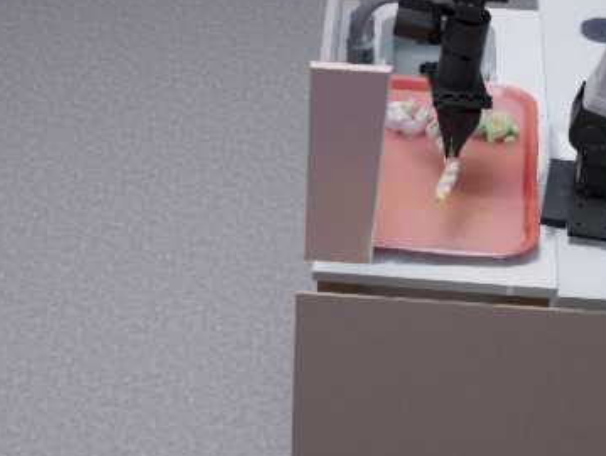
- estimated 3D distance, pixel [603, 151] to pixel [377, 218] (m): 0.31
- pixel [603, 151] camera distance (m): 2.26
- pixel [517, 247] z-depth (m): 2.27
